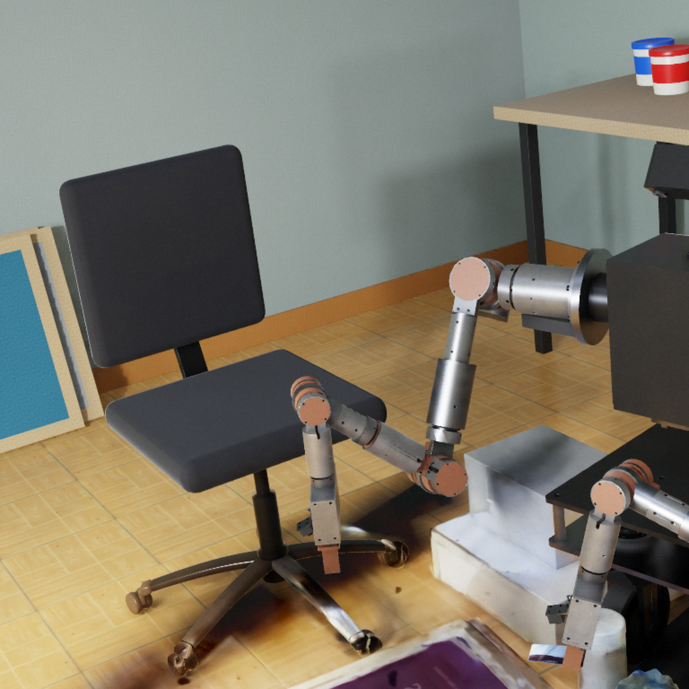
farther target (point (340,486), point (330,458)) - point (340,486)
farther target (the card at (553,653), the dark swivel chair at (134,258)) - the dark swivel chair
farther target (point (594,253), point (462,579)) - point (462,579)
